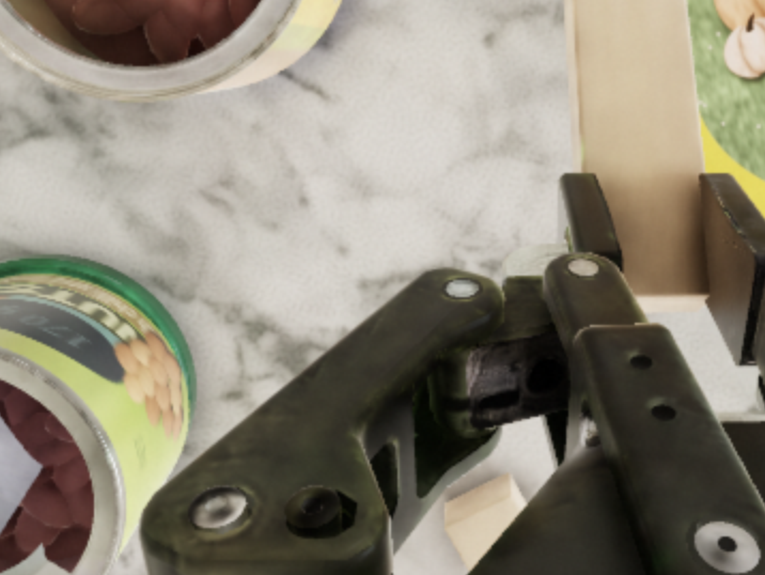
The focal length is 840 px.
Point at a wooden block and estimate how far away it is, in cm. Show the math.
Location: (610, 135)
Edges: (570, 139), (700, 132)
Apparent span = sqrt((700 - 570)**2 + (139 - 132)**2) = 130 px
Real span ~ 2.7 cm
Depth = focal length * real span / apparent span = 840 * 2.7 / 130 = 17.4 cm
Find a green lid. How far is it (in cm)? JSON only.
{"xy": [172, 334], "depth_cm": 26.5}
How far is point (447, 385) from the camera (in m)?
0.120
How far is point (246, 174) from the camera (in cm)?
26.4
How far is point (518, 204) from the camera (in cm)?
27.1
